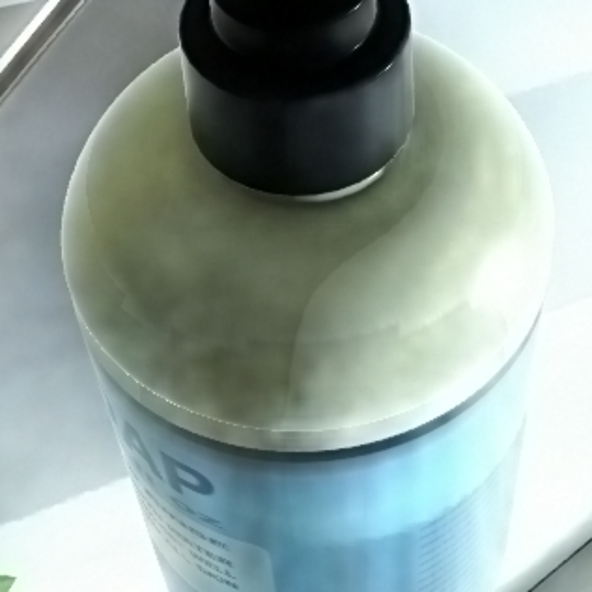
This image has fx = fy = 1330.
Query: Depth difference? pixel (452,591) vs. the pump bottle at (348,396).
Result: Pixel (452,591) is 2.4 in farther back.
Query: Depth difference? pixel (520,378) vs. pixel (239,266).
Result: Pixel (520,378) is 1.0 in farther back.
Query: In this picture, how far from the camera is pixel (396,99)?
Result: 6.1 in, roughly.
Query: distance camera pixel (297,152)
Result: It's about 6.0 in away.
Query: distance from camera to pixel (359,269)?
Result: Roughly 6.3 in.
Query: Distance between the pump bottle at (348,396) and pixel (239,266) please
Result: About 0.8 in apart.
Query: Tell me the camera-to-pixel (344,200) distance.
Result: Looks like 6.5 in.
